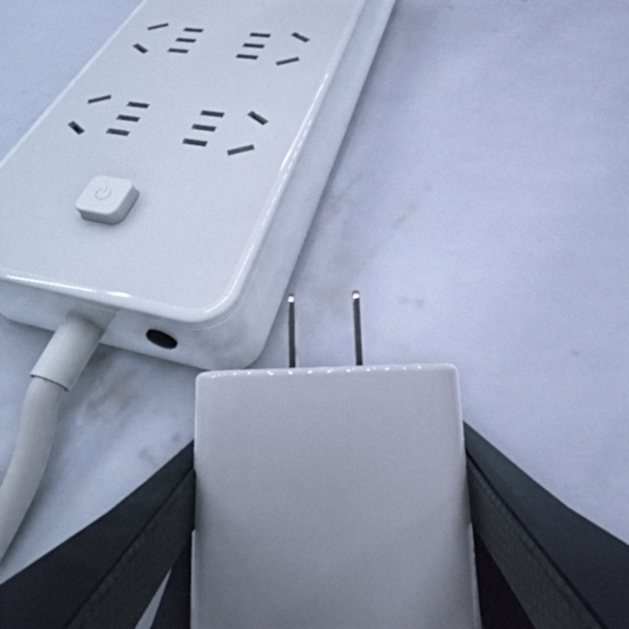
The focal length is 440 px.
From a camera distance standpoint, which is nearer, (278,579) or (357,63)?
(278,579)

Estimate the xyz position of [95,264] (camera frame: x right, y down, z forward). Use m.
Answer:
(-0.052, -0.012, 0.106)

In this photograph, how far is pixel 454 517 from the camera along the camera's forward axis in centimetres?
6.9

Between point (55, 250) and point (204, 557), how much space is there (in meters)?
0.081

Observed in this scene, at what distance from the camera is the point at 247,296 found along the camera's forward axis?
104 mm

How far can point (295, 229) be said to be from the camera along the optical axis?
12.8cm

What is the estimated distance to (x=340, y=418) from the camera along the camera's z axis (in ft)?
0.237

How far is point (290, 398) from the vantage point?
0.241ft

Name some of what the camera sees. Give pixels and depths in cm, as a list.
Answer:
- white wall charger plug (341,481): 7.0 cm

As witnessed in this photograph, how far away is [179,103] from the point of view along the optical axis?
0.135m

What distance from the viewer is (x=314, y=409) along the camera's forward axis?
0.238 feet

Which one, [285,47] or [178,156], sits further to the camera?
[285,47]

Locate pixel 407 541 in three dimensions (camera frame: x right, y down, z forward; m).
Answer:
(0.014, 0.035, 0.068)

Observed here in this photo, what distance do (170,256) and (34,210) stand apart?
0.044 m

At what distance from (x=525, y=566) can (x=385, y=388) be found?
0.098 ft

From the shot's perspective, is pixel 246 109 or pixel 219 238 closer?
pixel 219 238

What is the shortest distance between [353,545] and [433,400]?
2.6 centimetres

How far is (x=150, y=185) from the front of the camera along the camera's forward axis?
4.65 inches
